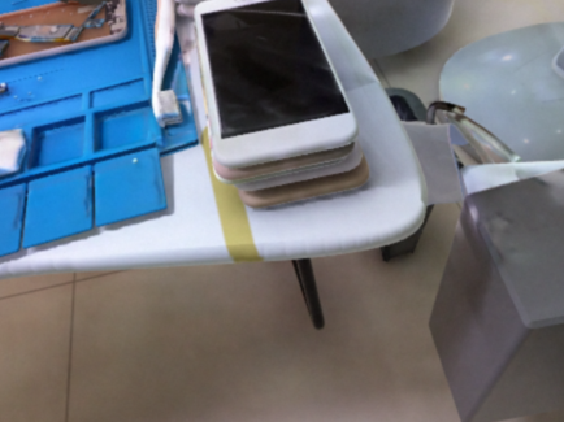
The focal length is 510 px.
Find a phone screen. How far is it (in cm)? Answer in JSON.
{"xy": [272, 77], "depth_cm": 29.0}
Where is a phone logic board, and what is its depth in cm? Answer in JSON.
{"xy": [4, 31], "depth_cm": 42.8}
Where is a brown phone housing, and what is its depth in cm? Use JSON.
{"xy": [86, 5], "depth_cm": 45.1}
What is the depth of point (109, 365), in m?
0.681
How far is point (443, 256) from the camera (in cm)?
74.4
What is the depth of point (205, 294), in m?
0.738
